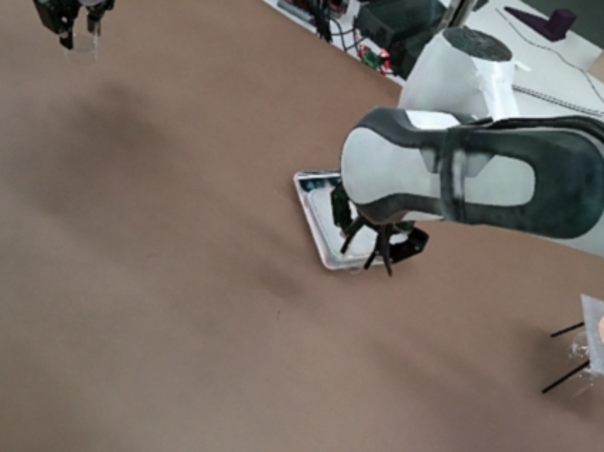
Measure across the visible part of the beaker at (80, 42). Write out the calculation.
Physical span ≈ 8.7 cm
Edges: (80, 66), (82, 12)
Apparent span = sqrt((82 - 80)^2 + (66 - 12)^2) = 54 px
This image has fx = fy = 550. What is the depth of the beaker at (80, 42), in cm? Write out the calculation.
Distance = focal length * physical span / apparent span = 550 * 8.7 / 54 = 88.6 cm
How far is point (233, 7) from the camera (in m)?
1.251
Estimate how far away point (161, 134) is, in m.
0.951
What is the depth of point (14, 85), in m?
0.920
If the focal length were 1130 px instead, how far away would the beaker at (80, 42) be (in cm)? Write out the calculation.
Distance = focal length * physical span / apparent span = 1130 * 8.7 / 54 = 182.1 cm
